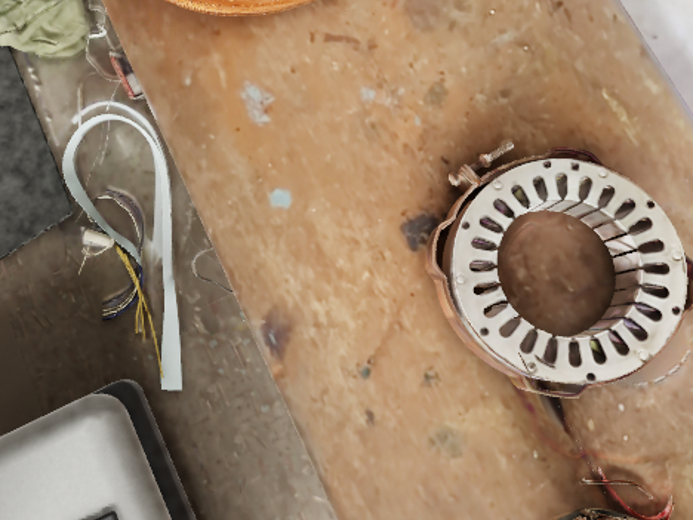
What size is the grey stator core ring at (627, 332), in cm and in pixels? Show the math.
Actual size ≈ 15.7 cm
Edge pixels: (493, 151), (619, 379)
Size in the image = √((619 − 493)² + (379 − 151)²) = 260 px
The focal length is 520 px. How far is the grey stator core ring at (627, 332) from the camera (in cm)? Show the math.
Depth = focal length × actual size ÷ size in the image = 520 × 15.7 ÷ 260 = 31.4 cm
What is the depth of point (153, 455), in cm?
70.4
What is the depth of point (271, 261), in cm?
34.5
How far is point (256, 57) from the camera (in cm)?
37.4
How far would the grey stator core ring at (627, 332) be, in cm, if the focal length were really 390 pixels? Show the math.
Depth = focal length × actual size ÷ size in the image = 390 × 15.7 ÷ 260 = 23.6 cm
